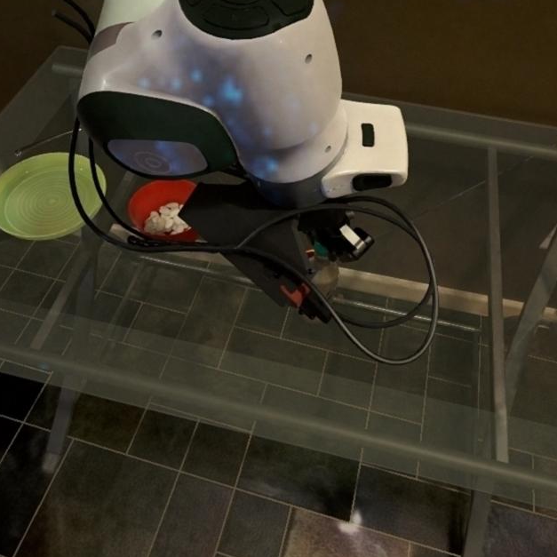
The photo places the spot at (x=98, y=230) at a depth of 48 centimeters.
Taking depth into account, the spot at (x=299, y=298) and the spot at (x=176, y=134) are 16 centimeters apart.
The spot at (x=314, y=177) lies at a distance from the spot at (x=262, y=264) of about 8 centimeters.
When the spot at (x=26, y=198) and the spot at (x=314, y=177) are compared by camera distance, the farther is the spot at (x=26, y=198).
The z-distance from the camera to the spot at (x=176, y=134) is 30 centimeters.
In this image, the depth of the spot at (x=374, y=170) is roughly 36 centimeters.
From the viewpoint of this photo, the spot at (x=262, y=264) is 39 centimeters away.
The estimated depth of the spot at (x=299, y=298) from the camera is 38 centimeters.
